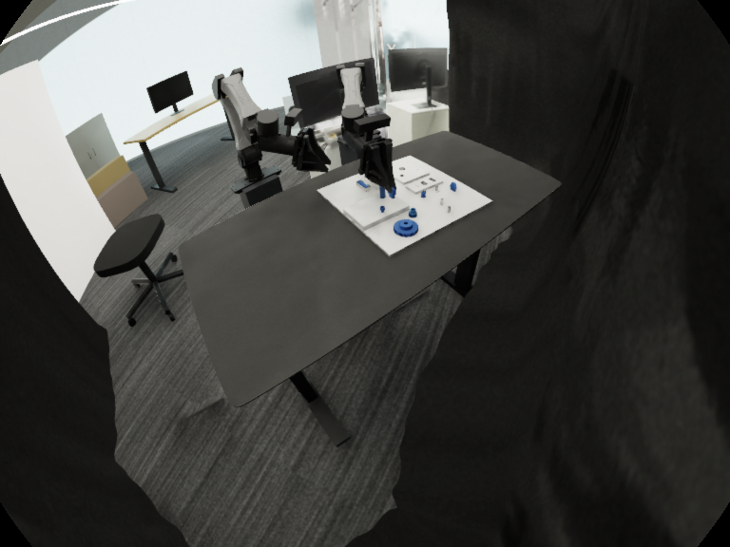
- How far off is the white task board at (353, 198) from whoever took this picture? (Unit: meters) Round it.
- ~0.9 m
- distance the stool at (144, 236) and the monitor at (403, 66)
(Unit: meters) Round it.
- ~2.1 m
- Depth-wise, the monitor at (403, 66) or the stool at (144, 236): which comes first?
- the stool
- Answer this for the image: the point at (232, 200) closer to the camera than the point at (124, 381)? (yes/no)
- no
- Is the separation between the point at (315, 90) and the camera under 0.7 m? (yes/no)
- no
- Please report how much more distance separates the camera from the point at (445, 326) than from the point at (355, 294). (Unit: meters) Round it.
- ~0.8 m
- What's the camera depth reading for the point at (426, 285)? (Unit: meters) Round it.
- ~0.6 m
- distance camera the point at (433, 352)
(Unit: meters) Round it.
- ~1.3 m
